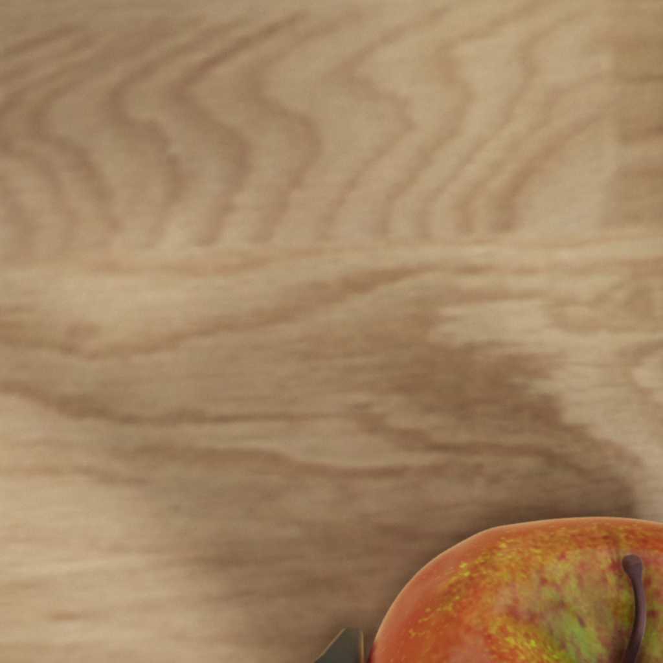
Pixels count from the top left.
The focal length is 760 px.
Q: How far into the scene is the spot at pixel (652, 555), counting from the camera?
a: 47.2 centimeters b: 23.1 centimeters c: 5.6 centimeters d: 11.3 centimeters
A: d
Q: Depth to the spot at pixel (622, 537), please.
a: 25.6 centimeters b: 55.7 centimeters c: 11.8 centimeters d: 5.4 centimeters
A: c
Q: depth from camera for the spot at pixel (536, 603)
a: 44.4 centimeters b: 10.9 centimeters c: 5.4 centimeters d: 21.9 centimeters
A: b
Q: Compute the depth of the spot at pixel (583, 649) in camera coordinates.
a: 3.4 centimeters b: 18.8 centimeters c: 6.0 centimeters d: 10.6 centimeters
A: d
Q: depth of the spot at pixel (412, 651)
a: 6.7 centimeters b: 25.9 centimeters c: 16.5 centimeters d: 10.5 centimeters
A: d
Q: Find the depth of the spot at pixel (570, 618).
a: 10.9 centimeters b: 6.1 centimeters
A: a
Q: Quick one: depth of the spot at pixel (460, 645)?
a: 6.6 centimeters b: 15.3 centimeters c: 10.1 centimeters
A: c
